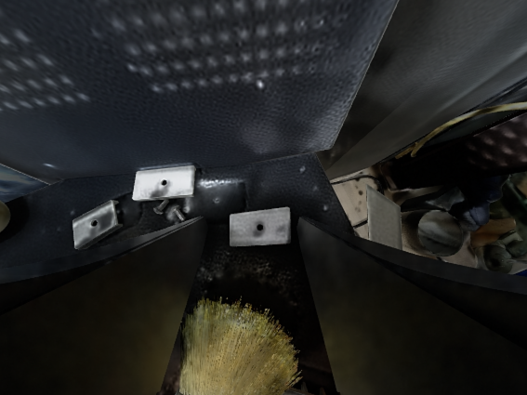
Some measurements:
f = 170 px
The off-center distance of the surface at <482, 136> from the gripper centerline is 38.4 centimetres right.
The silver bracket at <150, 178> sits 7.0 centimetres from the gripper's fingertips.
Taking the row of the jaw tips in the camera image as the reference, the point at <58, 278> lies below it.
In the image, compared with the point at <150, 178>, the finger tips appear lower.
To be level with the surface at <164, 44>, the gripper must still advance 1.1 centimetres.
